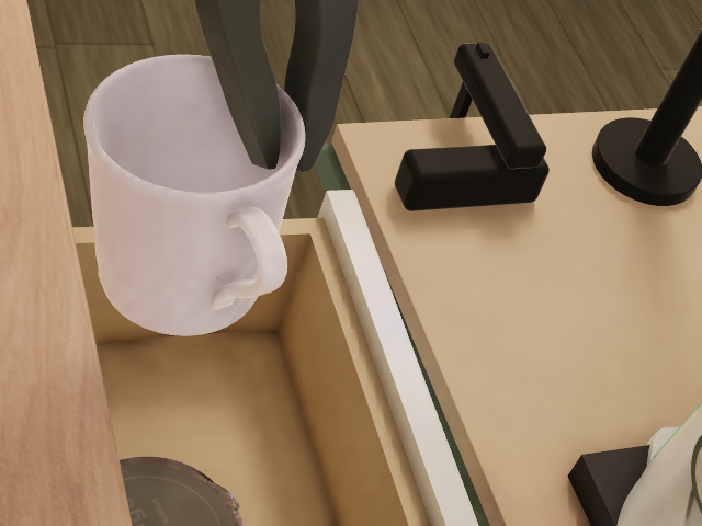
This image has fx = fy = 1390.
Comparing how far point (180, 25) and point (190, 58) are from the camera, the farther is point (180, 25).
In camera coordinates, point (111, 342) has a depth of 33.0 inches.
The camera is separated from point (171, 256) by 20.3 inches.
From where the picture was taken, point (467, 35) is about 93.2 inches away.
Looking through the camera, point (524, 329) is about 34.2 inches away.
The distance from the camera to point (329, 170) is 37.6 inches.
